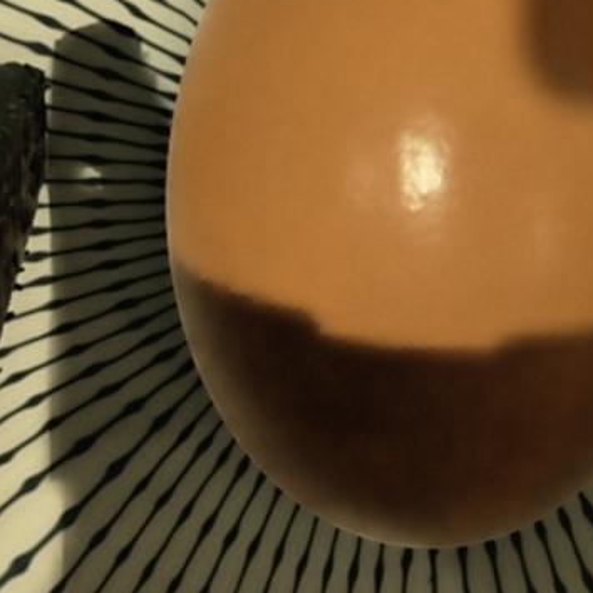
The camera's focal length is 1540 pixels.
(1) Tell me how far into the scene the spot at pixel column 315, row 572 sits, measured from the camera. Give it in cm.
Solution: Roughly 15.7 centimeters.
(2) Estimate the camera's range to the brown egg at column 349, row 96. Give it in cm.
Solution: Estimated at 10.1 centimeters.
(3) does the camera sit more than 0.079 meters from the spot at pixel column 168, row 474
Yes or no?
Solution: Yes
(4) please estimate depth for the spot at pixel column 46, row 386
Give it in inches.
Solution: About 6.0 inches.
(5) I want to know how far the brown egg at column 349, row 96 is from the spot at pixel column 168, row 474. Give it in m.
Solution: It comes to 0.064 meters.
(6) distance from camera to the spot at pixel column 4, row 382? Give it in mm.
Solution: It's roughly 151 millimeters from the lens.
